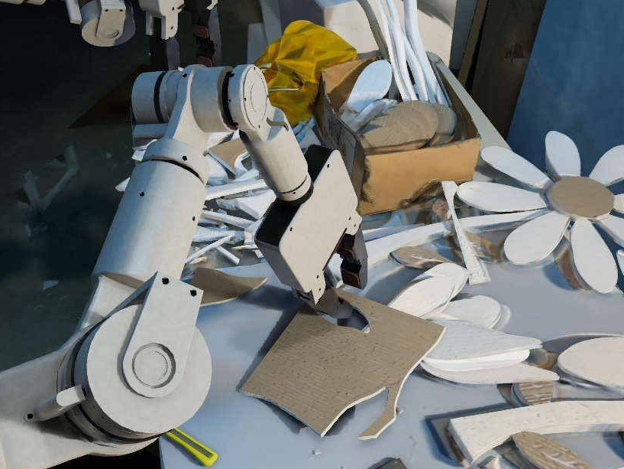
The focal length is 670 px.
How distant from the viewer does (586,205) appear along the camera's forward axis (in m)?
1.181

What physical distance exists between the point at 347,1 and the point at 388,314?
91.7 cm

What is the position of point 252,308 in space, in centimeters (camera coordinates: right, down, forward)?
(-9.5, 11.8, 106.8)

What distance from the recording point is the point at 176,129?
0.643 meters

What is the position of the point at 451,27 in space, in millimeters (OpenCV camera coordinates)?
(369, -547, 1798)

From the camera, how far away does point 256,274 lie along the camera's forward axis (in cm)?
112.0

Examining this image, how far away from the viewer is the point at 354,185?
1.254 metres

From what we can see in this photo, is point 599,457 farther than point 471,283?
No

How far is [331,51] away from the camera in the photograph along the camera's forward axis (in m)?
1.395

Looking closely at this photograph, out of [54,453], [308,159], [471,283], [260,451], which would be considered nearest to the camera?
[54,453]

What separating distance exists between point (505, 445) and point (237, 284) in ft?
1.554

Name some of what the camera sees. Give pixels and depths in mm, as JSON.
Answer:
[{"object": "yellow utility knife", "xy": [203, 454], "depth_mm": 879}, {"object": "brown foam board cutout", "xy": [318, 378], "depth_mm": 950}, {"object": "foam petal", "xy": [468, 376], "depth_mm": 948}]

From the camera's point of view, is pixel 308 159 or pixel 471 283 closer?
pixel 308 159

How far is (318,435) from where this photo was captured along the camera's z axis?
2.983 ft

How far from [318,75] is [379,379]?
26.74 inches

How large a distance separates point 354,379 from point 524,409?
0.233m

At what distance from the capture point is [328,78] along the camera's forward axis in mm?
1371

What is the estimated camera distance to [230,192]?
124.0 cm
